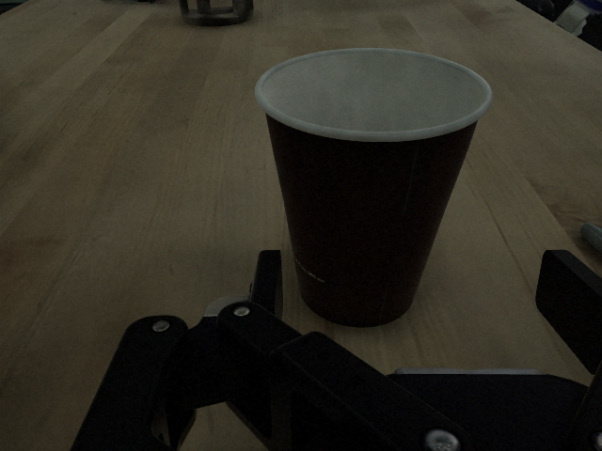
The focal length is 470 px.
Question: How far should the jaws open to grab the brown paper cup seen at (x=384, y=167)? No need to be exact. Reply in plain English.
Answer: roughly 7 cm

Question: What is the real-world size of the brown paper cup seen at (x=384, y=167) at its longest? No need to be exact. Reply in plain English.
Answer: around 12 cm

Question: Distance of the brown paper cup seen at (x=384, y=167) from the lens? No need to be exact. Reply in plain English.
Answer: Close to 16 cm.

